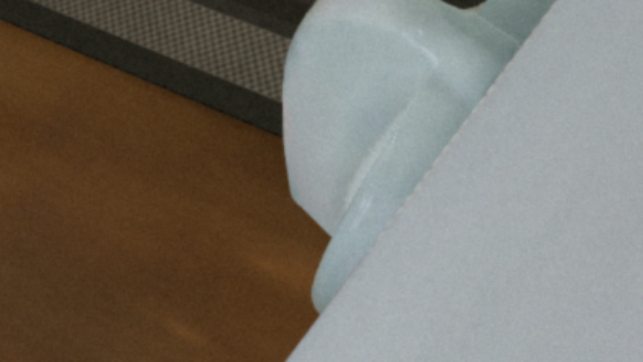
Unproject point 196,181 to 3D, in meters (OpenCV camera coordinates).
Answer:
(-0.109, 0.000, 1.326)

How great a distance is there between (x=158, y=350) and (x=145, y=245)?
4.21 inches

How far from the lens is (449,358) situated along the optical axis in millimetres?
98

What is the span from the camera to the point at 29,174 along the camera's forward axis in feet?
4.558

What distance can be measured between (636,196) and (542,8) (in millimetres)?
63

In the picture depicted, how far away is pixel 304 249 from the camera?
1250 mm

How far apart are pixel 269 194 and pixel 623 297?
1198 millimetres

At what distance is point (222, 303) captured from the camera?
4.088ft

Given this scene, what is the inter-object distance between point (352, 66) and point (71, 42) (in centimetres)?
132.4

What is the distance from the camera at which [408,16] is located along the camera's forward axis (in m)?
0.156

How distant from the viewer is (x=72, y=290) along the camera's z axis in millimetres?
1300

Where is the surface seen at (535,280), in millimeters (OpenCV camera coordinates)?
(14, 7, 100)

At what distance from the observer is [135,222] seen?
1.321 m

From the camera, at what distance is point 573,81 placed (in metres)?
0.109

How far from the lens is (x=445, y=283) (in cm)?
10.2

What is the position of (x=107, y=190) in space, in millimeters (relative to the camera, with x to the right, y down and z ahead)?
(-190, 8, 1351)
